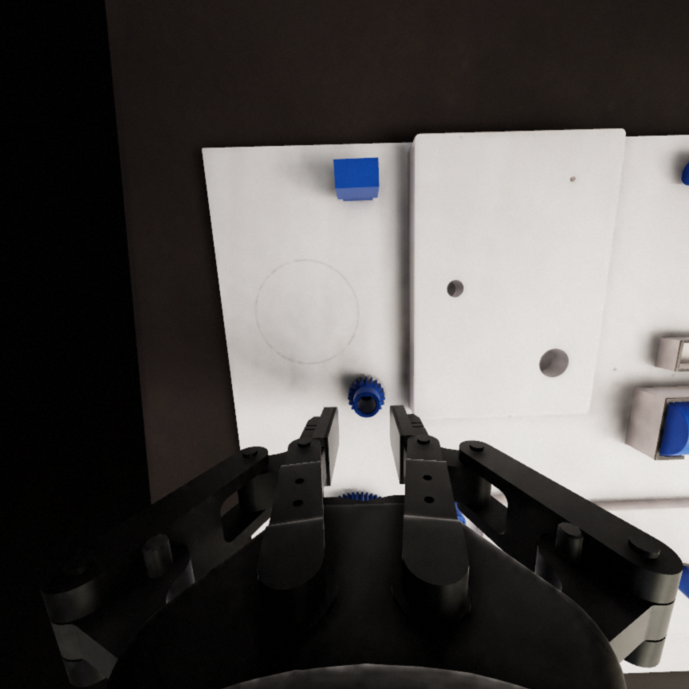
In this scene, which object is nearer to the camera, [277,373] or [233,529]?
[233,529]

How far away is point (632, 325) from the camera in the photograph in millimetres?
166

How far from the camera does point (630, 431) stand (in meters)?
0.173

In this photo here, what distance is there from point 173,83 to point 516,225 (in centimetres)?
19.7

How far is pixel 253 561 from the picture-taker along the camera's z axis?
6.2 cm

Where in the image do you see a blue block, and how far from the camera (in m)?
(350, 174), 0.142 m

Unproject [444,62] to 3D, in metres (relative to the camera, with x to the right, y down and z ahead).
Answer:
(0.055, -0.148, 0.161)

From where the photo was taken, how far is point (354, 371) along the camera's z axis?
18.2 centimetres

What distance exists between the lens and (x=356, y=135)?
6.69 inches

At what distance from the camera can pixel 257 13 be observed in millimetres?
166

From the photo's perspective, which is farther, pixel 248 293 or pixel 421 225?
pixel 248 293

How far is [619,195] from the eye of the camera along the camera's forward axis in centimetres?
15.7

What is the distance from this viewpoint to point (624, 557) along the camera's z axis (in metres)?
0.054

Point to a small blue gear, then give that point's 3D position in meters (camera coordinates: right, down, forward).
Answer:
(378, 391), at (0.021, 0.029, 0.172)

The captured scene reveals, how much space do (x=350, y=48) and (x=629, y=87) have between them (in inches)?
6.00

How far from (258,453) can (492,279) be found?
0.143 meters

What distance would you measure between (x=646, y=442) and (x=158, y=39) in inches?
14.01

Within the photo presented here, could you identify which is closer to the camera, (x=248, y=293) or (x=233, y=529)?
(x=233, y=529)

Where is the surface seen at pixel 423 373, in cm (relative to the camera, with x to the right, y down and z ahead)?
(4.7, 1.8, 16.6)
